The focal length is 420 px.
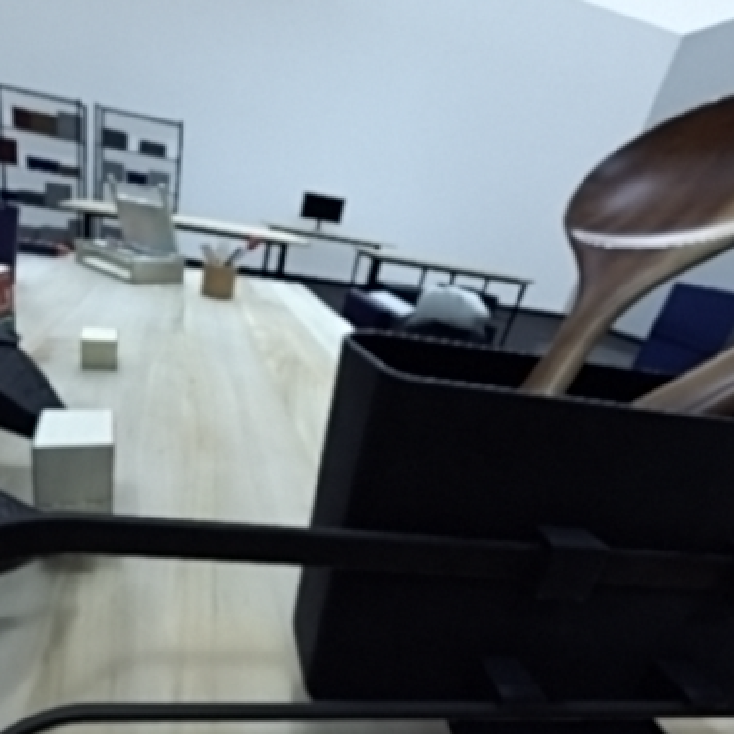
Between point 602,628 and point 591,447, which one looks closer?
point 591,447

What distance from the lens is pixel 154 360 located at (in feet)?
1.235

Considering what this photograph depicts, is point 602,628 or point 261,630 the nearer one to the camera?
point 602,628

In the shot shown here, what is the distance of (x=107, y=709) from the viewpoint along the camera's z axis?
74mm

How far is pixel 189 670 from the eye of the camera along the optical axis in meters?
0.137

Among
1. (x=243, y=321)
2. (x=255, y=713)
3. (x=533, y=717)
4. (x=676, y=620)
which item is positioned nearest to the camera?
(x=255, y=713)

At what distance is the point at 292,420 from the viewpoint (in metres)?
0.341

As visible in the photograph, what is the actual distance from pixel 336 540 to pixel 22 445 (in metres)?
0.237

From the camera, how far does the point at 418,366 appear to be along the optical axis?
0.143 metres

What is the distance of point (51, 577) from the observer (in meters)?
0.146

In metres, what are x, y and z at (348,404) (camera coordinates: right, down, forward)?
(-0.007, 0.009, 0.103)

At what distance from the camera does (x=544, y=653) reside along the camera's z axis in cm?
12.5

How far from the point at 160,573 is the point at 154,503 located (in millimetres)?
47

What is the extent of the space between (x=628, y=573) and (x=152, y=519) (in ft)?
0.361

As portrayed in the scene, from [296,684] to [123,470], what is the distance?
0.148 meters

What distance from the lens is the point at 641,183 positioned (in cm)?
19.5

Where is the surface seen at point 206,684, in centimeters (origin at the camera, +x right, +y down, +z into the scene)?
(-5.9, 11.2, 13.5)
